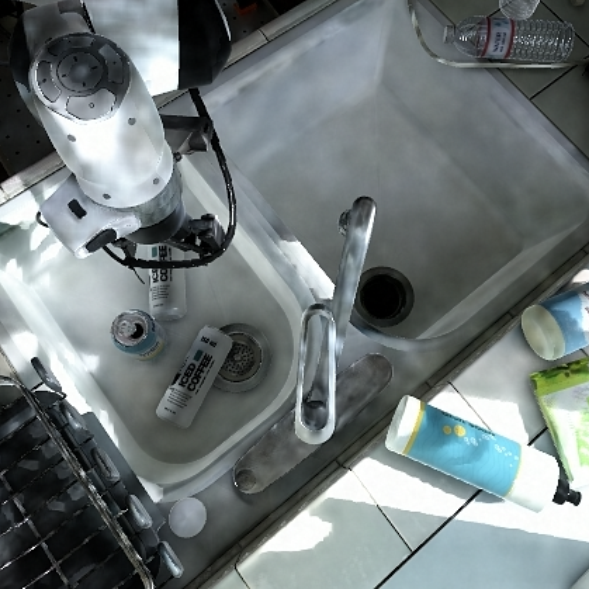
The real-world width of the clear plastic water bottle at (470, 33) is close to 59 millimeters.
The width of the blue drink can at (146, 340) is 63 millimeters.
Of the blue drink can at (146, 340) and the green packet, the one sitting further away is the blue drink can.
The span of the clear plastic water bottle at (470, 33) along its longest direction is 185 millimeters.
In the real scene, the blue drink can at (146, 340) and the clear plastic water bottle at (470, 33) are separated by 681 millimeters, point to point.
